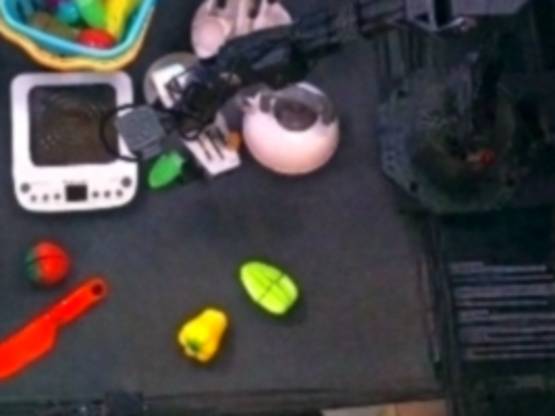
Find the distance between the surface at (x=504, y=327) and the camera. Report lengths in metres. Answer in a sentence.

The camera is separated from the surface at (x=504, y=327) by 1.91 meters.

Find the distance between the white rounded container at (x=277, y=148) and the camera. Report lengths in metres. Answer in a sentence.

The camera is separated from the white rounded container at (x=277, y=148) by 1.90 meters.

Find the distance between the surface at (x=262, y=38) and the camera. Report lengths in metres. Answer in a sentence.

The camera is separated from the surface at (x=262, y=38) by 1.68 meters.

Find the distance between the surface at (x=300, y=258) and the camera. Report lengths in metres. Answer in a sentence.

The camera is separated from the surface at (x=300, y=258) by 1.91 meters.

Find the distance between the surface at (x=71, y=61) and the camera. Report lengths in metres. Answer in a sentence.

The camera is separated from the surface at (x=71, y=61) by 1.84 meters.

Find the distance between the surface at (x=526, y=292) and the camera. Report lengths in metres. Answer in a sentence.

The camera is separated from the surface at (x=526, y=292) by 1.93 meters.

